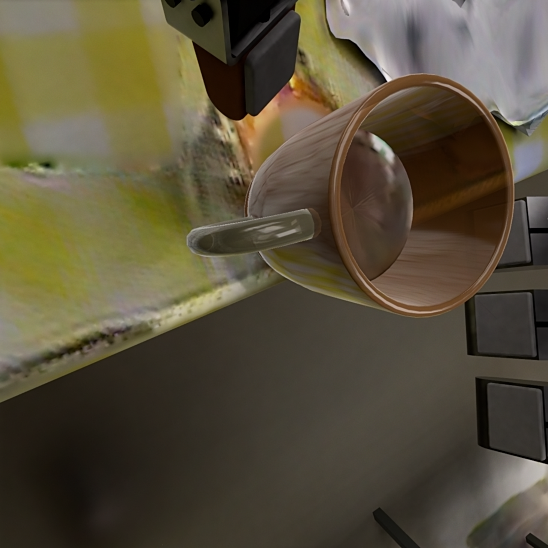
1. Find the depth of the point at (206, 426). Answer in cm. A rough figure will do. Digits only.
98
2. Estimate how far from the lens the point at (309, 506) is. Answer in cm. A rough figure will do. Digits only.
113
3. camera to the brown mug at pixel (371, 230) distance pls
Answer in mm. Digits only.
172
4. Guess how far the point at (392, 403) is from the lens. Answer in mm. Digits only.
1213
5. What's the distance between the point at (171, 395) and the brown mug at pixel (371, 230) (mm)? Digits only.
877
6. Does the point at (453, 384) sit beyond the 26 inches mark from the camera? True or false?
true
